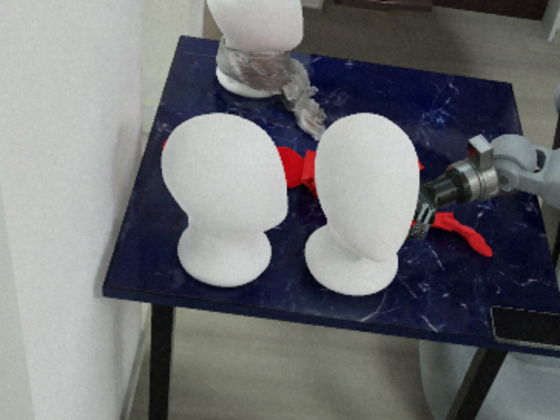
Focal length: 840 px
<question>Work out whether the grey scarf @ 272,73 or the surface at 431,190 is the more distant one. Answer in a sentence.</question>
<answer>As for the grey scarf @ 272,73 and the surface at 431,190, the farther away is the grey scarf @ 272,73.</answer>
<question>How far away does the phone @ 551,331 sit from the point where this was shot? Answer in a sentence.</question>
<answer>The camera depth at the phone @ 551,331 is 1.45 m.</answer>
<question>Find the depth of the surface at 88,196. Answer in a sentence.</question>
<answer>The estimated depth of the surface at 88,196 from the camera is 1.31 m.</answer>
